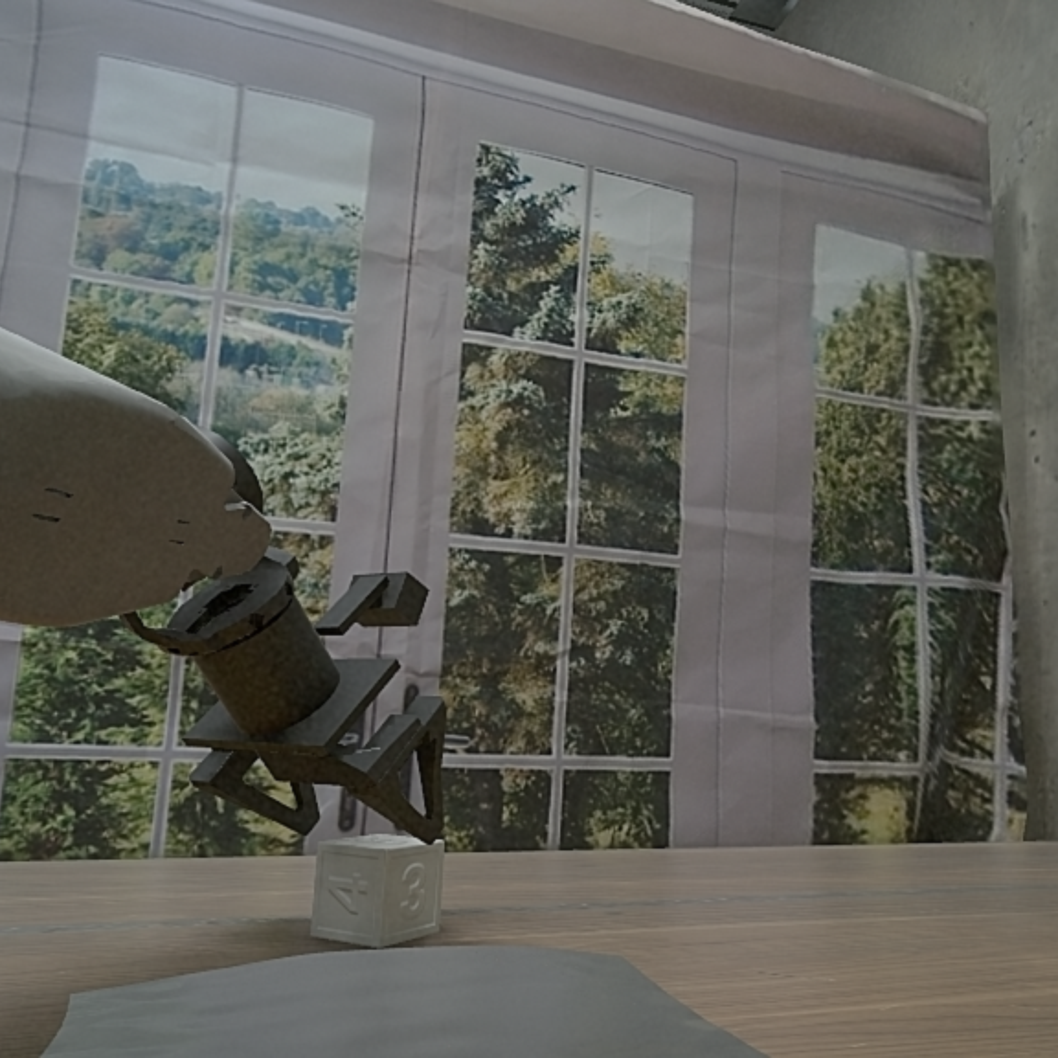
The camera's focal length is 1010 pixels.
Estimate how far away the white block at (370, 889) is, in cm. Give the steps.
True size ≈ 7.0 cm
Edge pixels: (314, 885), (440, 895)
Apparent size = √((440 − 314)² + (895 − 885)²) = 126 px
Depth = focal length × true size / apparent size = 1010 × 7.0 / 126 = 56.1 cm
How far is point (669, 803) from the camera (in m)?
0.989
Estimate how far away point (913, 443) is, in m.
1.155
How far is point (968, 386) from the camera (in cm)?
118.9
